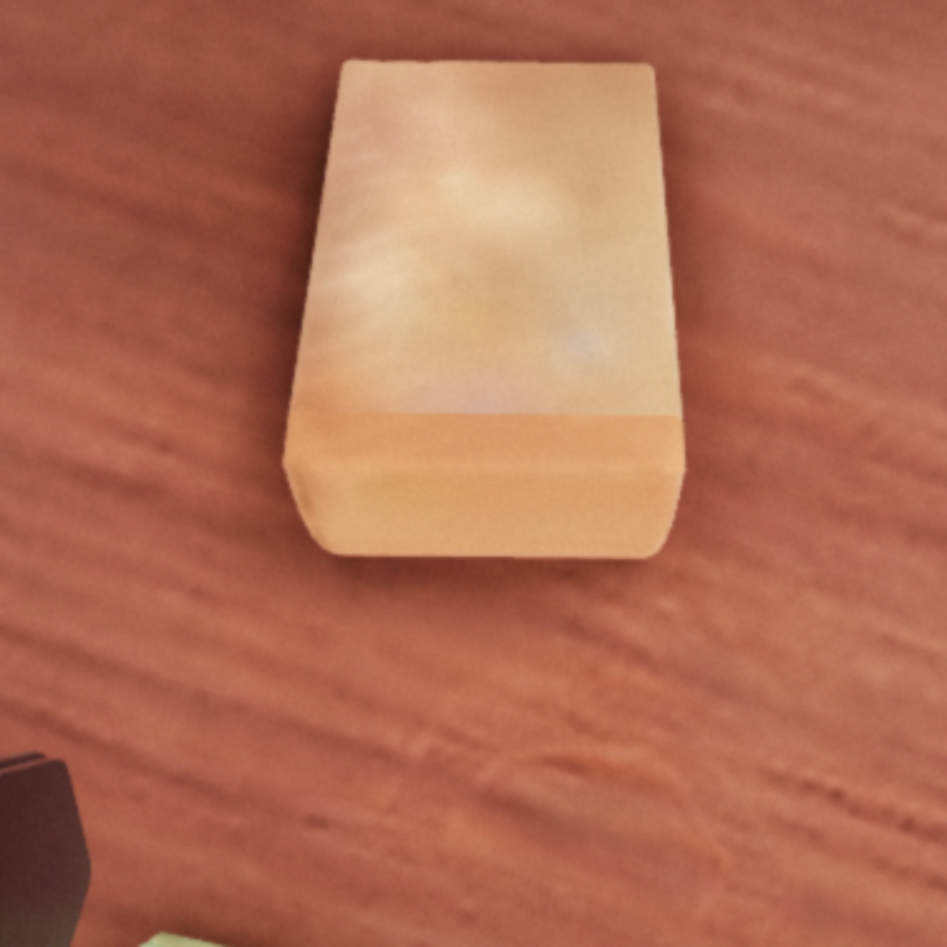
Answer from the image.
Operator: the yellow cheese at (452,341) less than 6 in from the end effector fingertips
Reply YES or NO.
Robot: YES
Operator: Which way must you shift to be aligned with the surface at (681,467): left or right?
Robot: right
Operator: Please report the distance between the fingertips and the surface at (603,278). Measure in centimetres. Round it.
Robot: 7
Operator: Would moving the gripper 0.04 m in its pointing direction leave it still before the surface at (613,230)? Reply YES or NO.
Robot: YES
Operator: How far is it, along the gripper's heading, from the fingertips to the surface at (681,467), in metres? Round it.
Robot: 0.04
